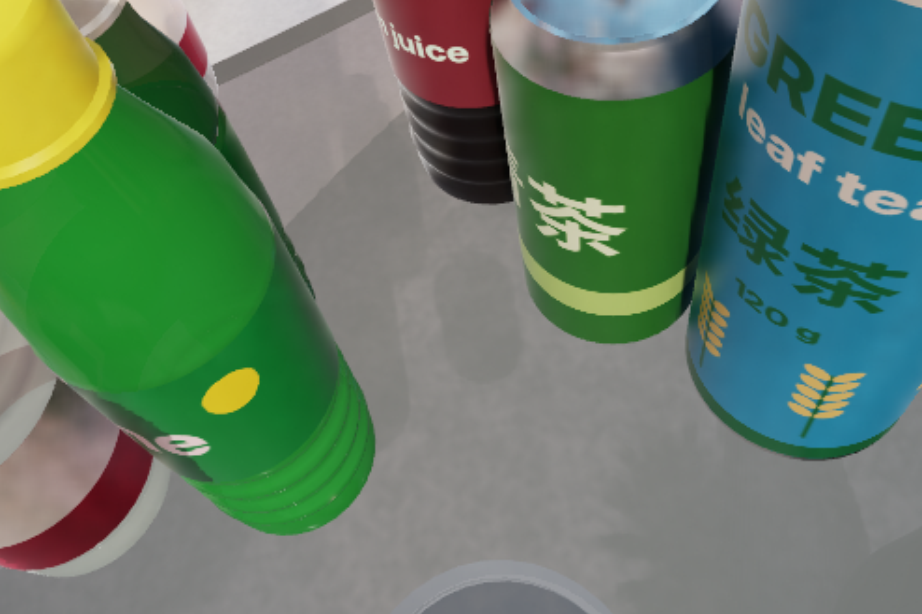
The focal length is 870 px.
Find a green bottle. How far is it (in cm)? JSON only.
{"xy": [152, 310], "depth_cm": 15.5}
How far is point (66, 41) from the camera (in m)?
0.131
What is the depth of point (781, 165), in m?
0.164
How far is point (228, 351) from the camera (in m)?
0.172
